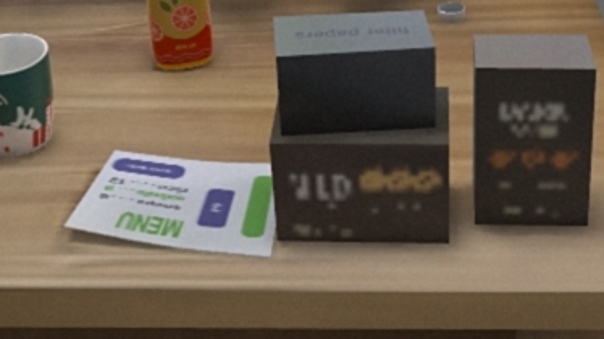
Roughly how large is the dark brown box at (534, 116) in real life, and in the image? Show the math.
Physical size ≈ 16.7 cm
Opposite edges: (534, 34), (534, 225)
Apparent size = 225 - 34 = 191 px
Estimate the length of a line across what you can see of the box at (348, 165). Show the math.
Physical size ≈ 14.8 cm
Opposite edges: (271, 165), (448, 165)
Apparent size = 448 - 271 = 177 px
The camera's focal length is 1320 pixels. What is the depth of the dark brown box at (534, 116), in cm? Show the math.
Distance = focal length * physical size / apparent size = 1320 * 16.7 / 191 = 115.4 cm
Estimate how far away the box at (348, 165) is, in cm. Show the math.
Distance = focal length * physical size / apparent size = 1320 * 14.8 / 177 = 110.4 cm
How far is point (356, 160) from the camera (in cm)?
110.6
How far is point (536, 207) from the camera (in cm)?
113.9
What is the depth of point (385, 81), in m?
1.095
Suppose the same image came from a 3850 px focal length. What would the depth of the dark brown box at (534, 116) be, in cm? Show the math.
Distance = focal length * physical size / apparent size = 3850 * 16.7 / 191 = 336.6 cm
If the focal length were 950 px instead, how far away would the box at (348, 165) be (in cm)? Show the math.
Distance = focal length * physical size / apparent size = 950 * 14.8 / 177 = 79.4 cm
